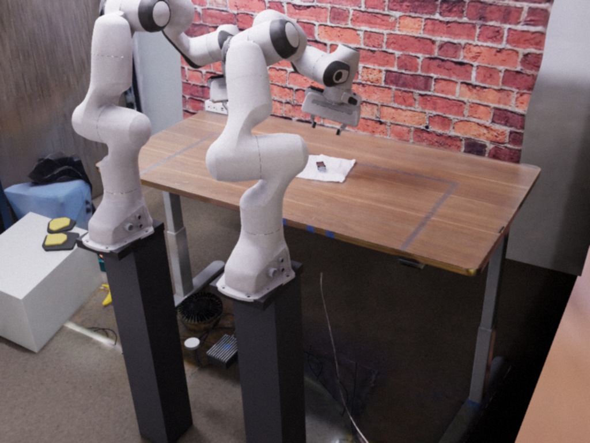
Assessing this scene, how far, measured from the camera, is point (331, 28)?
255.3 cm

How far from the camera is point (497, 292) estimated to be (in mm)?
2260

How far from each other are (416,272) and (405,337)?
1.691 ft

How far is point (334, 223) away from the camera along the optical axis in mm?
2052

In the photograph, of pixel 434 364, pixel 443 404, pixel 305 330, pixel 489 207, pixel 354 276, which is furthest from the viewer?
pixel 354 276

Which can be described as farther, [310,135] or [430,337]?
[430,337]

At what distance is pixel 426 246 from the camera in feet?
6.292

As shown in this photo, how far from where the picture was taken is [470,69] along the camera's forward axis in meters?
2.330

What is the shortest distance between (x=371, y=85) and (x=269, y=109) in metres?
1.018

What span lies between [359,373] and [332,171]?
88.6 cm

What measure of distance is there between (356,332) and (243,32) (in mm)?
1612

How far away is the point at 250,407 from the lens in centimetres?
202.0

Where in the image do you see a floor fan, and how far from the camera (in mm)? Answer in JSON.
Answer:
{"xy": [189, 312], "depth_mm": 2972}

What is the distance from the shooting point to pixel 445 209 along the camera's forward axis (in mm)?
2106

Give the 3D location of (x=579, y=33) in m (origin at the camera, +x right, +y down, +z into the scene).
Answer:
(1.213, -0.800, 2.805)

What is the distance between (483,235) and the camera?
1.963 m

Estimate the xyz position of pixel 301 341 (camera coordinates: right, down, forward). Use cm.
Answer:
(1.8, 35.7, 196.2)

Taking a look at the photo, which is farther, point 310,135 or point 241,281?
point 310,135
